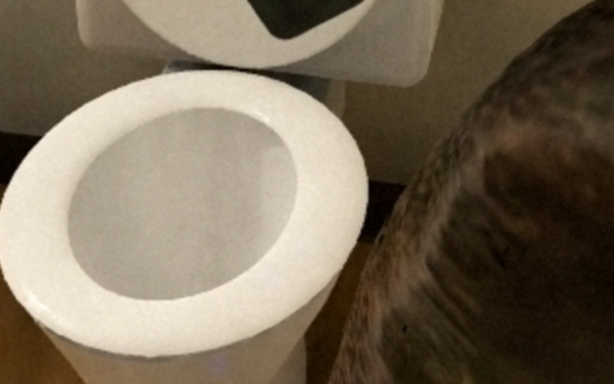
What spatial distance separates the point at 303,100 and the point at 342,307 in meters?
0.431

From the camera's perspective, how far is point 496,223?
33.1 cm

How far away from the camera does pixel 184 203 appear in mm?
1664

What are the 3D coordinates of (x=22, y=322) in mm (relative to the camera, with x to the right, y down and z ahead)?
(-380, 175, 1905)

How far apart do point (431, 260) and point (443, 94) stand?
1.547 metres

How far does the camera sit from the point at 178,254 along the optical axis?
5.466ft

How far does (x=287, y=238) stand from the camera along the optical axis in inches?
55.61

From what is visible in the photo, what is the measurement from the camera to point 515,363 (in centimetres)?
34.6

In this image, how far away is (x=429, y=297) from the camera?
1.220 feet

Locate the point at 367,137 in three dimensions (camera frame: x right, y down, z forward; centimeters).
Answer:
(8.1, -7.4, 196.5)

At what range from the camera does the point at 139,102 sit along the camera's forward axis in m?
1.592

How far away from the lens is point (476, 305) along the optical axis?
0.350 m

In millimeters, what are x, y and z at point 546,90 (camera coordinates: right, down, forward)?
(51, -22, 316)

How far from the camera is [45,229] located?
141.5 cm
